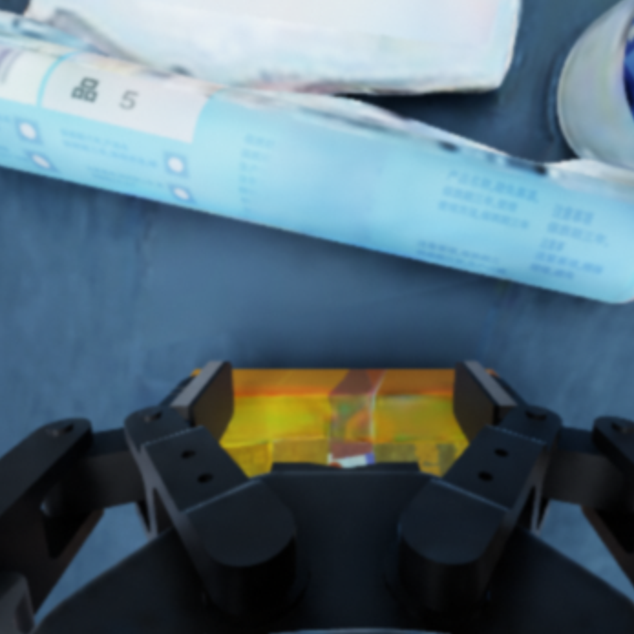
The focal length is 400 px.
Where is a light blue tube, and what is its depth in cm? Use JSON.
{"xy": [15, 112], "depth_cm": 13.0}
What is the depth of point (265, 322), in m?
0.196
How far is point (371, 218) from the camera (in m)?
0.143
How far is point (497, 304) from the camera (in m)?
0.196
